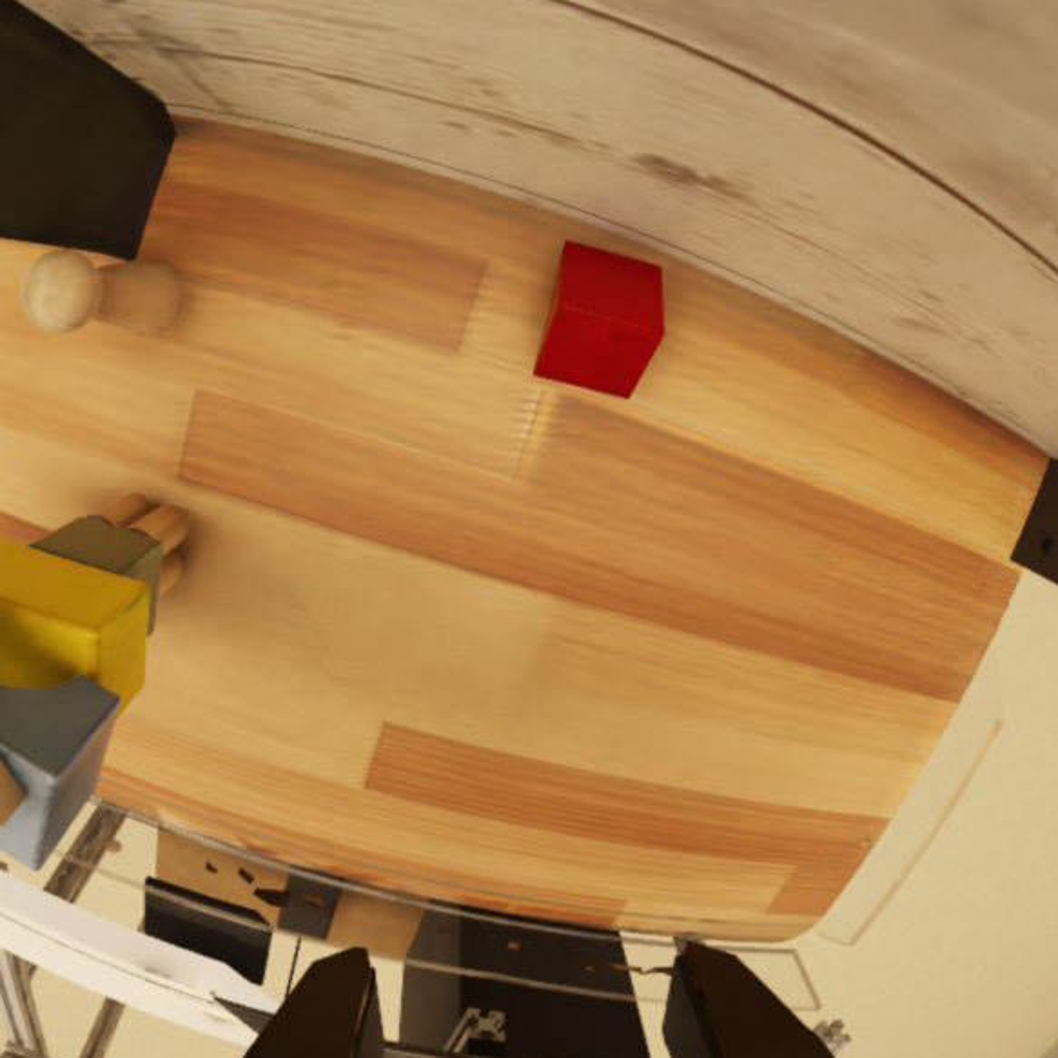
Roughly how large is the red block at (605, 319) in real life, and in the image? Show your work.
Physical span ≈ 4.0 cm
Edges: (588, 389), (622, 255)
Span in pixels = √((622 - 588)² + (389 - 255)²) = 138 px
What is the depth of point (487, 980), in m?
0.47
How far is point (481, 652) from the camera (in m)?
0.21
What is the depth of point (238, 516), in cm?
20.1
